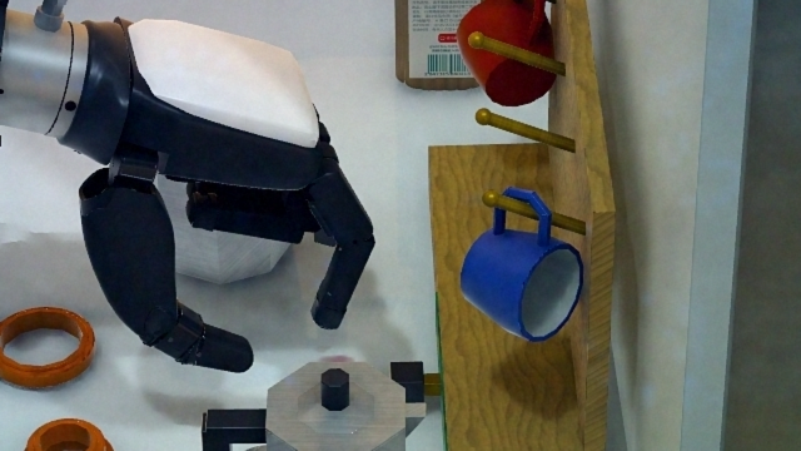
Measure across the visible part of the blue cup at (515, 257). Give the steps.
True size ≈ 5.3 cm
Edges: (479, 236), (579, 296)
Size in pixels = √((579 − 479)² + (296 − 236)²) = 117 px
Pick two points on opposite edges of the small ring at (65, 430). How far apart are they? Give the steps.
True size ≈ 3.3 cm
Edges: (31, 434), (102, 434)
Size in pixels = 102 − 31 = 71 px
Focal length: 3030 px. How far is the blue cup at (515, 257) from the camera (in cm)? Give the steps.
Distance from the camera = focal length × true size ÷ size in pixels = 3030 × 5.3 ÷ 117 = 137.3 cm
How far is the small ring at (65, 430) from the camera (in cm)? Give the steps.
Distance from the camera = focal length × true size ÷ size in pixels = 3030 × 3.3 ÷ 71 = 140.8 cm
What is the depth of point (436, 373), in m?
1.453
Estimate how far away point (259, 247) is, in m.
1.529
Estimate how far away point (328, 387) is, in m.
1.274
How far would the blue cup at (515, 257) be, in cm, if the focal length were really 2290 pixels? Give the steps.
Distance from the camera = focal length × true size ÷ size in pixels = 2290 × 5.3 ÷ 117 = 103.7 cm
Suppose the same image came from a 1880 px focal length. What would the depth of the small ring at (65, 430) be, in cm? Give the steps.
Distance from the camera = focal length × true size ÷ size in pixels = 1880 × 3.3 ÷ 71 = 87.4 cm
